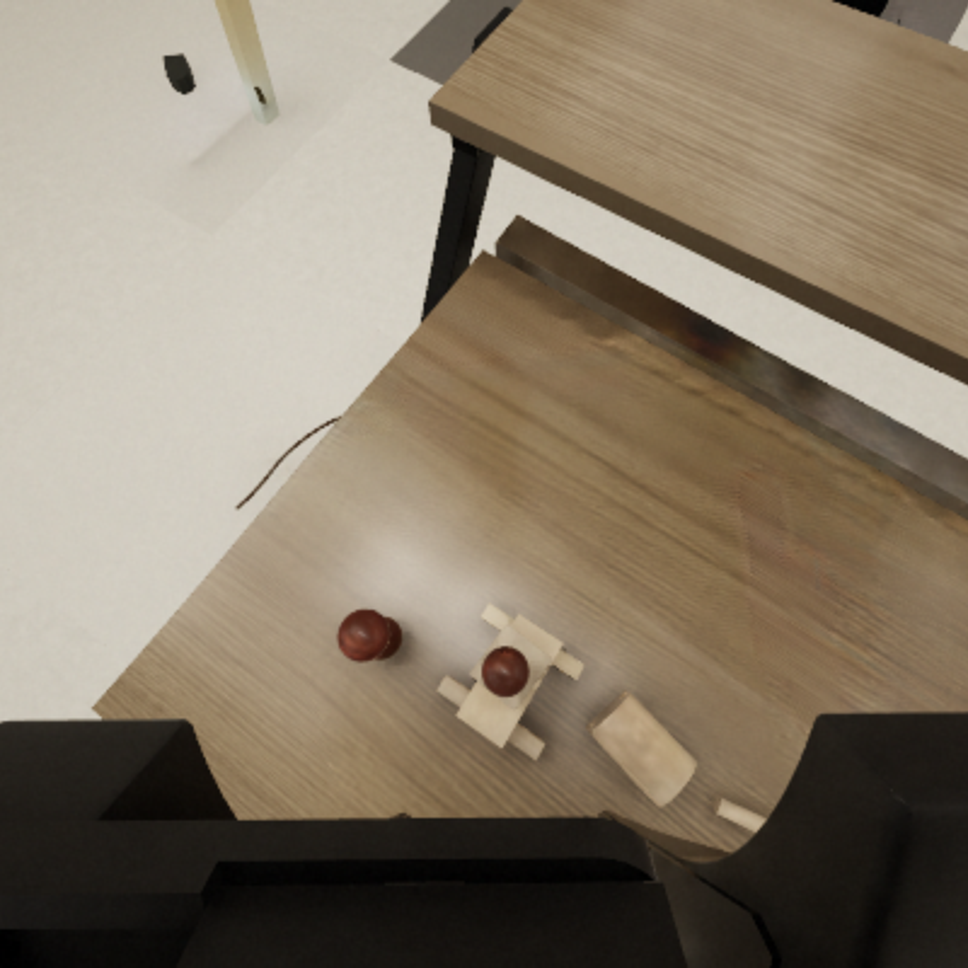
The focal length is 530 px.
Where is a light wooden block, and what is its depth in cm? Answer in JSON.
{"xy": [635, 734], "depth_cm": 28.0}
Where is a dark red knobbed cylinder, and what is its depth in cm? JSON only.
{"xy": [364, 627], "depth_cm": 27.0}
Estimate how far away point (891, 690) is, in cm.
31.6
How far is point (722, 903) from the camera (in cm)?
6.7
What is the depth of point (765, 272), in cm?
25.5
